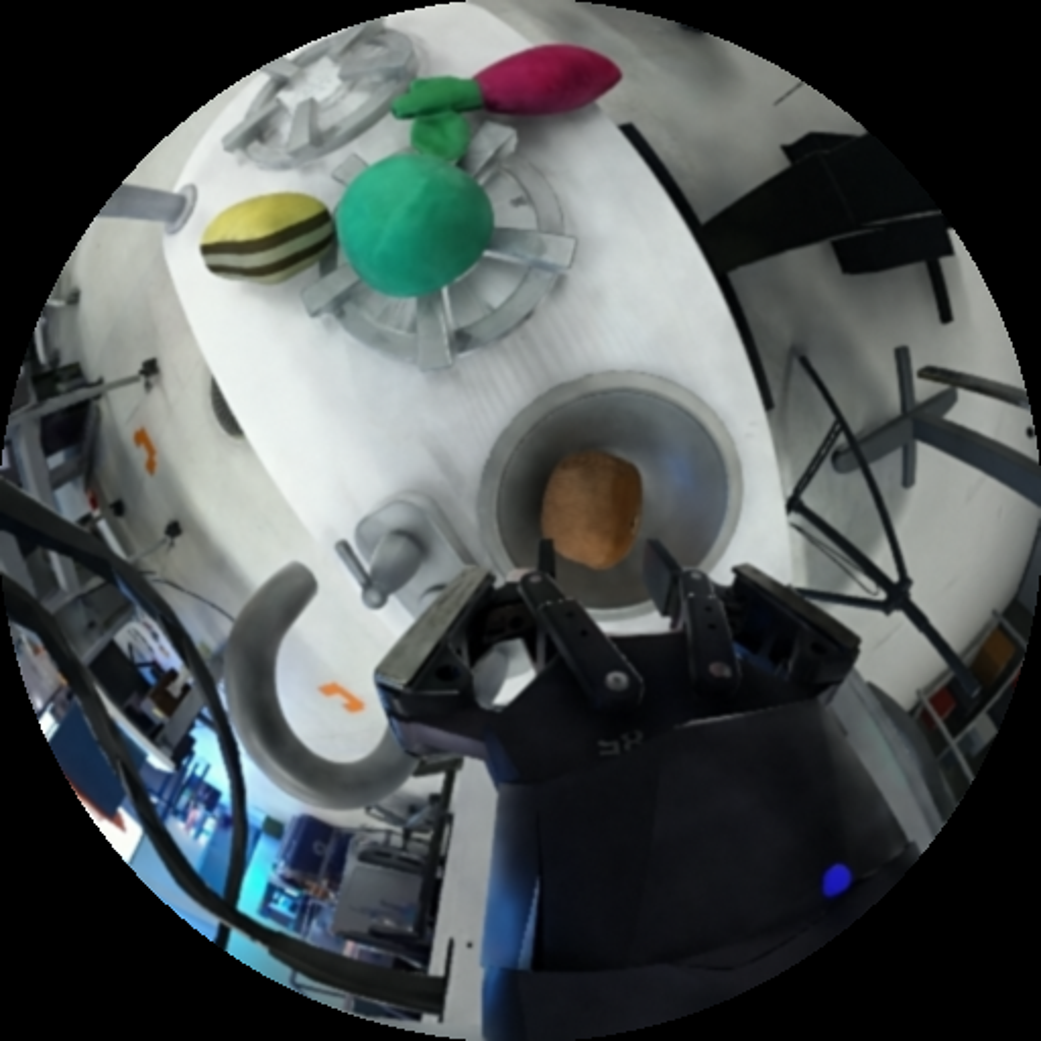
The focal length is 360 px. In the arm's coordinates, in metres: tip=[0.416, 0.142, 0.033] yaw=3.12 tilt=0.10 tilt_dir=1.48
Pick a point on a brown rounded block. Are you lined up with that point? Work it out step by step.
Brown rounded block: at (602, 509)
Going straight down, the gripper lands at: (590, 528)
Error right in the image ≈ 0.007 m
Error up in the image ≈ 0.011 m
Image right, in the arm's axes = (cos(yaw), sin(yaw)) = (cos(3.12), sin(3.12)) = (-1.000, 0.022)
Image up, in the arm's axes = (-sin(yaw), cos(yaw)) = (-0.022, -1.000)
Move = error right · image right + error up · image up = 0.007 · (-1.000, 0.022) + 0.011 · (-0.022, -1.000) = (-0.007, -0.011) m
Goal = tip + move = (0.416, 0.142) + (-0.007, -0.011) = (0.409, 0.131) m
Distance to move = √((-0.007)² + (-0.011)²) = 0.013 m
Lined up (within 0.02 m)? 0.013 < 0.02, so yes
